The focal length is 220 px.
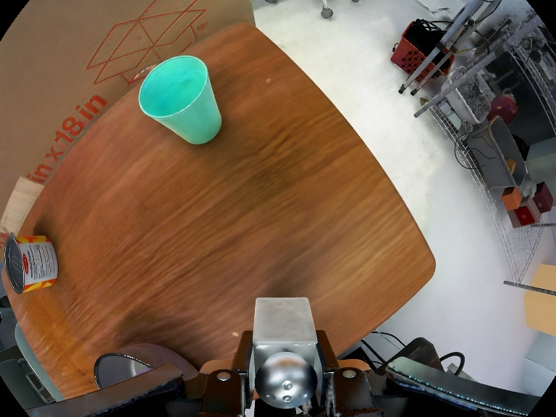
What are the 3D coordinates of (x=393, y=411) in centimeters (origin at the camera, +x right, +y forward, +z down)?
(3.8, 4.4, 6.6)

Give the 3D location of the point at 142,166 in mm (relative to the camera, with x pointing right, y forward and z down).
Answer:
(-125, 178, -38)

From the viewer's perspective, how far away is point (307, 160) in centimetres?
18.0

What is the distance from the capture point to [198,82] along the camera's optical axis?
14.3cm

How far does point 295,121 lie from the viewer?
0.18 m

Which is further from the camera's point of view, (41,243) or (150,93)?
(41,243)

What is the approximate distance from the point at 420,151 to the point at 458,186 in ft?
1.06

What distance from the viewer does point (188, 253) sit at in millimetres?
174

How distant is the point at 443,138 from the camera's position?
0.98 metres

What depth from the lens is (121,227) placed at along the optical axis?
174mm

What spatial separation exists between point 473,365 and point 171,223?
2042 mm

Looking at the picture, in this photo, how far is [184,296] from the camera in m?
0.17

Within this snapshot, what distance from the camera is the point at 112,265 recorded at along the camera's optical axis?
0.562ft

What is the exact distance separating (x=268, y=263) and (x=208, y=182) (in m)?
0.08

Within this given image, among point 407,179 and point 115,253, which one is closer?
point 115,253

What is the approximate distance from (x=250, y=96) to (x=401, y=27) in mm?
1692

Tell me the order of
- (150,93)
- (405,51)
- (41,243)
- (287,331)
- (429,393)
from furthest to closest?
(405,51)
(41,243)
(150,93)
(287,331)
(429,393)

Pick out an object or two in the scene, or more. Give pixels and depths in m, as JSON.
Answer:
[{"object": "tin can", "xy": [35, 271], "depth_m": 0.131}, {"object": "turquoise cup", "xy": [174, 79], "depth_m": 0.135}, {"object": "white shaker", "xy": [282, 343], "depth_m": 0.084}]
